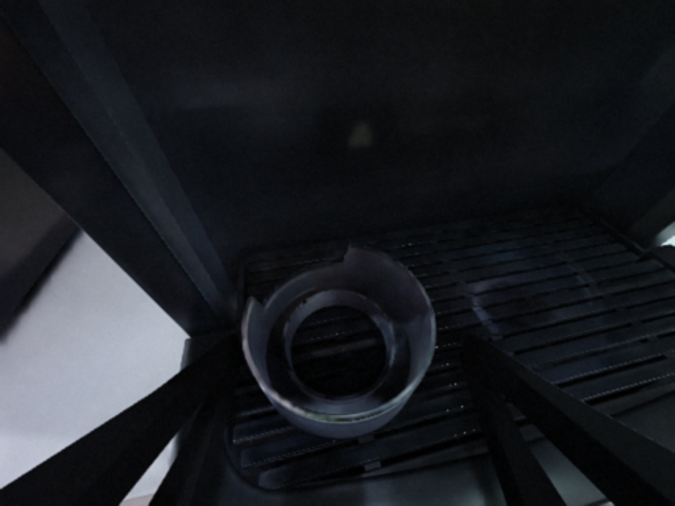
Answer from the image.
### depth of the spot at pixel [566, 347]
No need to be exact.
Its depth is about 0.12 meters.

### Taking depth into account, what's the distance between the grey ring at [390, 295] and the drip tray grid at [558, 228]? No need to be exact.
I get 0.15 meters.

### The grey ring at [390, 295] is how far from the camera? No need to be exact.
Maybe 0.13 meters.

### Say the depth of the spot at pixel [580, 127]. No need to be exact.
Maybe 0.15 meters.

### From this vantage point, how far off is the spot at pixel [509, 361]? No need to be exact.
It's 0.08 meters away.

